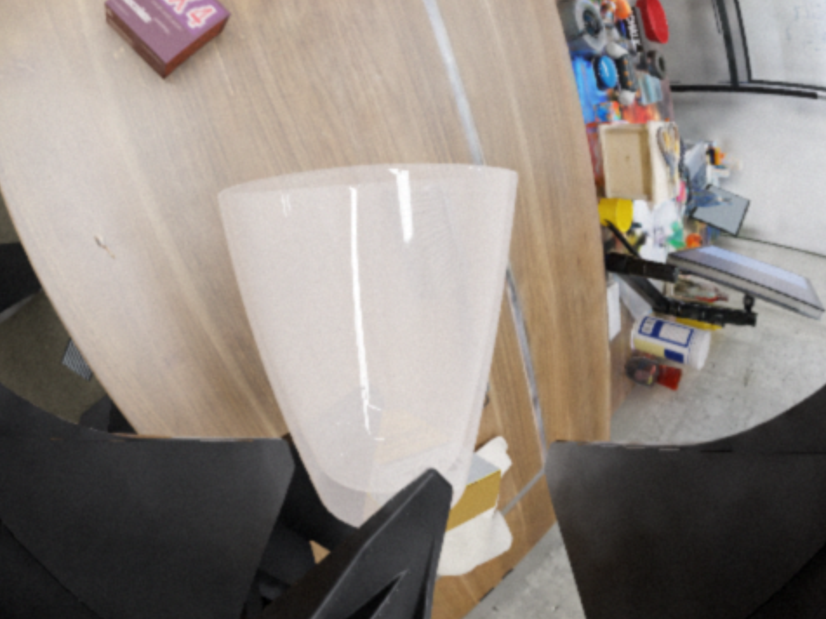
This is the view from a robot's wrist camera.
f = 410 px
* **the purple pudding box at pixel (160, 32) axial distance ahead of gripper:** 7.9 inches
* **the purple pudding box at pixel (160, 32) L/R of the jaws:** Left
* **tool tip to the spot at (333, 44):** 15.4 inches
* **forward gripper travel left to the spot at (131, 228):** 7.4 inches
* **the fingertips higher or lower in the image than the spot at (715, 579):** Higher
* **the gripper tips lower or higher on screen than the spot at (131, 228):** Lower
